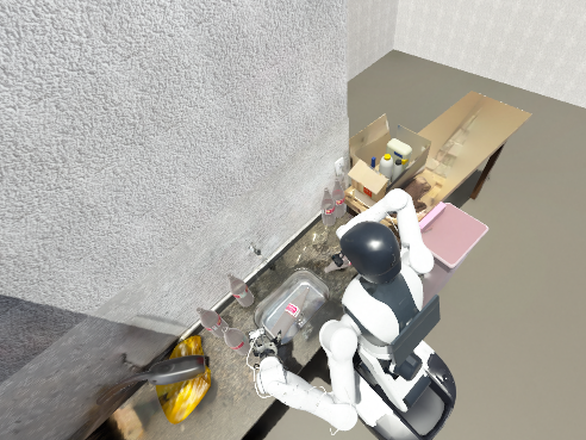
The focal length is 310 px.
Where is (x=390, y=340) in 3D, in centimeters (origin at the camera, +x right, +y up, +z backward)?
(37.4, -45.8, -116.6)

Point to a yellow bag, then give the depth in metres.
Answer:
(188, 391), 1.494 metres

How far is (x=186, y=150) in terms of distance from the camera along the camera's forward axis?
1048 millimetres

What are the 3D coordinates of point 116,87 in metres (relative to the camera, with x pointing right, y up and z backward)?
(-0.450, 0.340, -0.804)

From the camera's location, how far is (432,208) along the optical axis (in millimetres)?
1857

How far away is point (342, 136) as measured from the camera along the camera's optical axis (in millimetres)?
1668

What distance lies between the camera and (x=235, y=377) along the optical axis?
152.5 cm

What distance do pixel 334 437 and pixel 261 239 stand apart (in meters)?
1.450

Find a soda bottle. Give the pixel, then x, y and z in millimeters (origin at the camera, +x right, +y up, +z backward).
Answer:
[330,214], at (230, 37, -1832)

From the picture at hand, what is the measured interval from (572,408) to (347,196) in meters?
1.994

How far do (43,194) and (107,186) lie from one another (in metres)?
0.149

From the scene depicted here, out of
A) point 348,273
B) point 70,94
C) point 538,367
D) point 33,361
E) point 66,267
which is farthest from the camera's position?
point 538,367

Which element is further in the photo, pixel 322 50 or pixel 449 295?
pixel 449 295

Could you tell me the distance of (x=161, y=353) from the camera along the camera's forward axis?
62.14 inches

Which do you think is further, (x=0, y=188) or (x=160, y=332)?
(x=160, y=332)

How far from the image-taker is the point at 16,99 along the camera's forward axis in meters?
0.688

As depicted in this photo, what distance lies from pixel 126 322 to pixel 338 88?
1375 millimetres

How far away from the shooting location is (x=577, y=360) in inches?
81.19

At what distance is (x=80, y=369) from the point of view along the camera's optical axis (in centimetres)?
125.0
